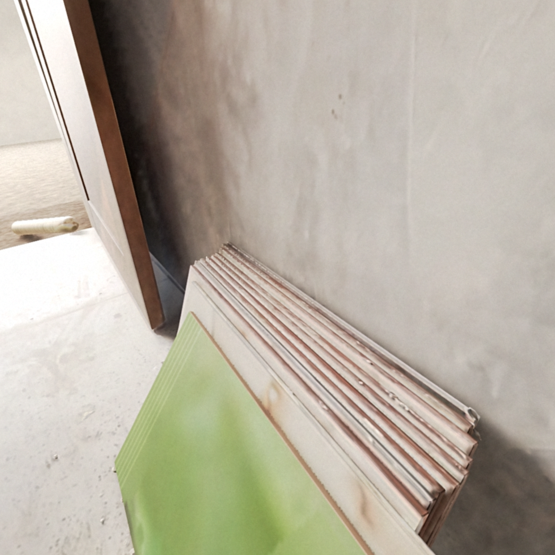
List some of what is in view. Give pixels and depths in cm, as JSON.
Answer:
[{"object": "marble tile", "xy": [378, 525], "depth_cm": 22.3}]

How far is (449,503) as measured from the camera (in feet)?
0.727

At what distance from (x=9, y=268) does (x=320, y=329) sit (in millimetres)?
1130

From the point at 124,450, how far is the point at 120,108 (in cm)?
75.6

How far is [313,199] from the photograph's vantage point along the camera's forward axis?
1.120 feet

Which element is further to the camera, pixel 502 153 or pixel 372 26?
pixel 372 26

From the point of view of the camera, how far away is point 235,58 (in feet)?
1.217

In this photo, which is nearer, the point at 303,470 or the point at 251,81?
the point at 303,470

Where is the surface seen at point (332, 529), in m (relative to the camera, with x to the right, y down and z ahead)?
(0.037, 0.170, 0.238)

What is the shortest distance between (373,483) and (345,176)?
0.767 feet

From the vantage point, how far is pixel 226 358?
37.8cm

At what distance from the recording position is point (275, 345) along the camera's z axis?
34.0cm

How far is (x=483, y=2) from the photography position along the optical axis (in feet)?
0.587

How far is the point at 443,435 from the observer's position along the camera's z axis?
0.244 metres

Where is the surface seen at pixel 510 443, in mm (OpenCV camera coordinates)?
(168, 120, 254)

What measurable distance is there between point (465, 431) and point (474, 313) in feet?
0.273

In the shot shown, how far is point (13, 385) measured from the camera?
0.634 metres

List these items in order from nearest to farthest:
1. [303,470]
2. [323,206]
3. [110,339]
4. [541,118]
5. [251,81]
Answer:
[541,118] → [303,470] → [323,206] → [251,81] → [110,339]
